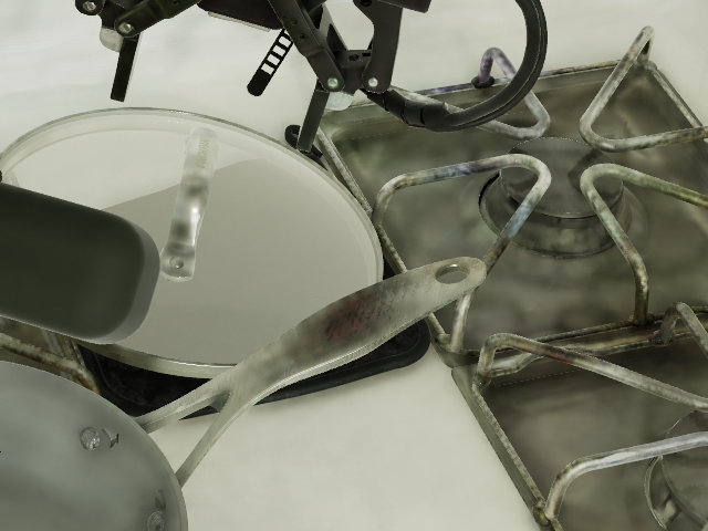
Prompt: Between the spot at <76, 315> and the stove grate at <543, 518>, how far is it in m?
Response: 0.61 metres.

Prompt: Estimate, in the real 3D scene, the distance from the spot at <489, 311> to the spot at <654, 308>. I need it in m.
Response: 0.09 metres.

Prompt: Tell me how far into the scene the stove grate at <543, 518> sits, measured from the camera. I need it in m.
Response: 1.13 metres.

